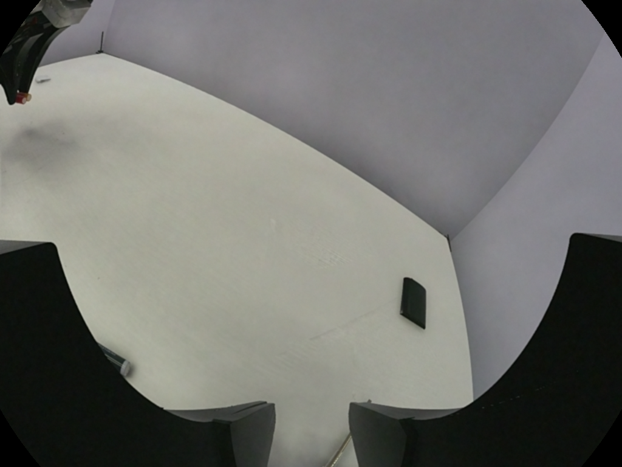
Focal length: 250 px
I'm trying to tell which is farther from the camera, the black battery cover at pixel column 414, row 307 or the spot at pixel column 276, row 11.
Of the two, the black battery cover at pixel column 414, row 307 and the spot at pixel column 276, row 11, the farther is the spot at pixel column 276, row 11.
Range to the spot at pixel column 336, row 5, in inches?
In camera coordinates, the spot at pixel column 336, row 5 has a depth of 12.3 in.
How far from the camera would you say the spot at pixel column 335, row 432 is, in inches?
From where the picture was taken, the spot at pixel column 335, row 432 is about 5.4 in away.
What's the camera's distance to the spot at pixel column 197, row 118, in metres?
The estimated depth of the spot at pixel column 197, row 118 from the camera is 0.348 m.
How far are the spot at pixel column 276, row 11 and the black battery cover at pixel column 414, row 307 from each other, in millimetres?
The distance of the spot at pixel column 276, row 11 from the black battery cover at pixel column 414, row 307 is about 558 mm.
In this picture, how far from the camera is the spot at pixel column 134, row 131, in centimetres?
Along the camera's viewing axis, the spot at pixel column 134, row 131 is 25.6 cm out.
